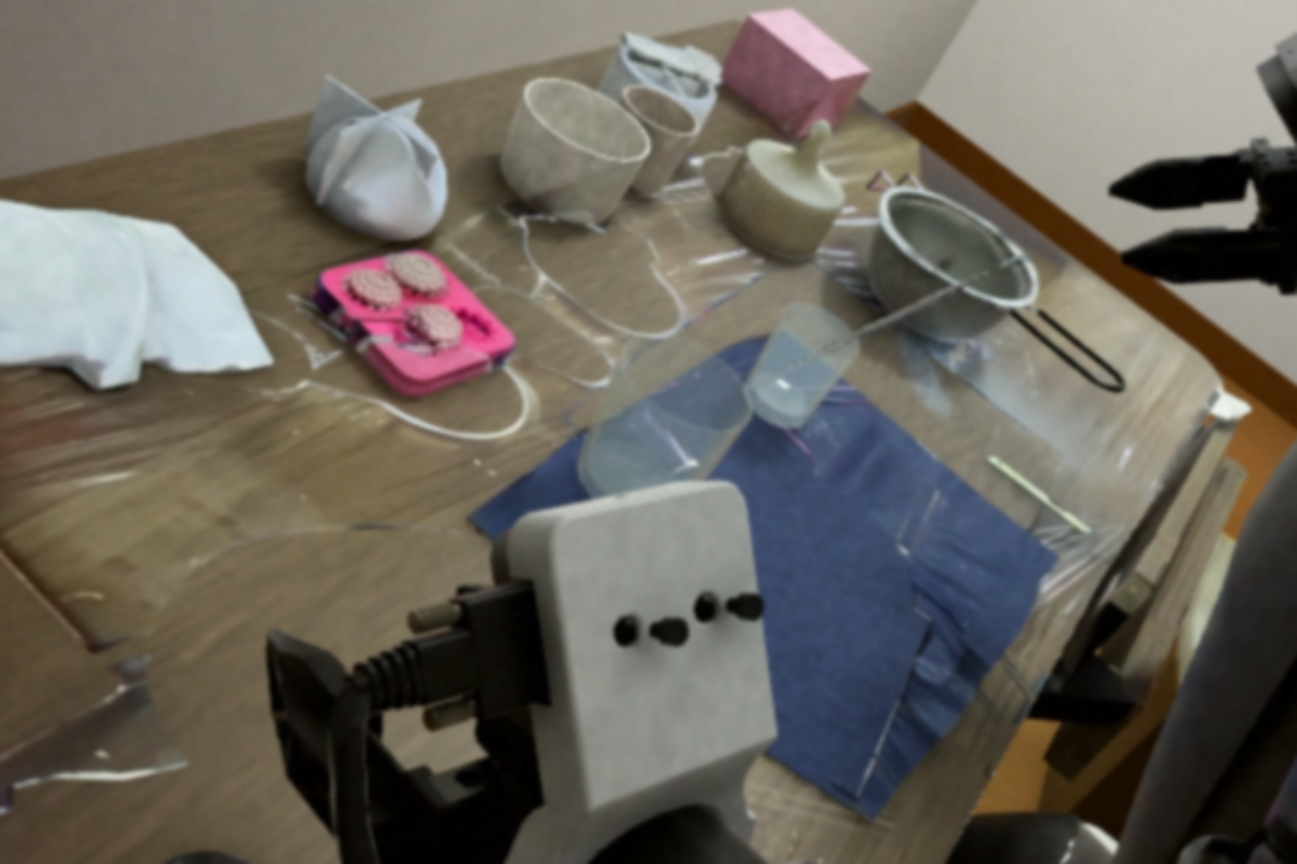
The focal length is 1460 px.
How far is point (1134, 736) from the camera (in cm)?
154.8
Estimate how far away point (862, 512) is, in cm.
85.2
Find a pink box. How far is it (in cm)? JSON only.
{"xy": [801, 88], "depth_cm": 119.0}
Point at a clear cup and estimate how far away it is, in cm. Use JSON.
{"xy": [797, 366], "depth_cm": 84.2}
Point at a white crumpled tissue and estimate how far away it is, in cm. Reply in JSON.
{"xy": [156, 281], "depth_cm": 69.4}
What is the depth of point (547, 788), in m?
0.28
